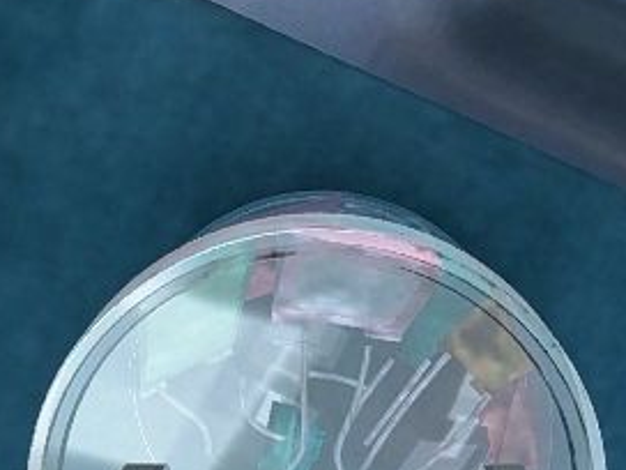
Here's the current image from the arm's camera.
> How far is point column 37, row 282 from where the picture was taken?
22.5 cm
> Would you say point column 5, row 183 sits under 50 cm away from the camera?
yes
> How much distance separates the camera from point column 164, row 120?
21.9 cm
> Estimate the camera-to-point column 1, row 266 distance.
22.5 cm
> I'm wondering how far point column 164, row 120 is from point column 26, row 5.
4.1 cm
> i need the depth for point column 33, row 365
22.8 cm
